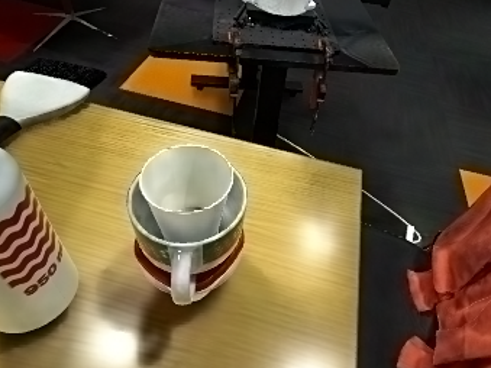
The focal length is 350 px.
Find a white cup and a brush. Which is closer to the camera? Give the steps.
White cup: pixel (191, 203), depth ≈ 42.3 cm
Brush: pixel (48, 84), depth ≈ 64.4 cm
Compare the depths: 42.3 < 64.4
Closer: white cup
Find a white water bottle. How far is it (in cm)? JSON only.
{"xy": [28, 281], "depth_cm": 32.2}
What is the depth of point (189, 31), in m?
0.815
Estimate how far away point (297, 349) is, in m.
0.424
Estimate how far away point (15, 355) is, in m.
0.373
